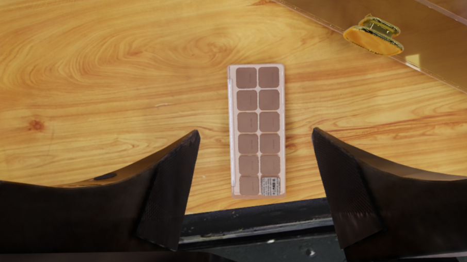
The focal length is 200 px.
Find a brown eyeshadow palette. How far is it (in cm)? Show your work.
Position in the image: (251, 95)
Endpoints: (255, 63), (257, 198)
Size in the image = √((257 − 255)² + (198 − 63)²) = 135 px
Real size ≈ 12.8 cm
Distance from the camera = focal length × real size / size in the image = 200 × 12.8 / 135 = 19.0 cm
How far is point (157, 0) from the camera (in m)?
0.187
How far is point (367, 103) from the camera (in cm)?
19.2
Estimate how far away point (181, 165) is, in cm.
11.4
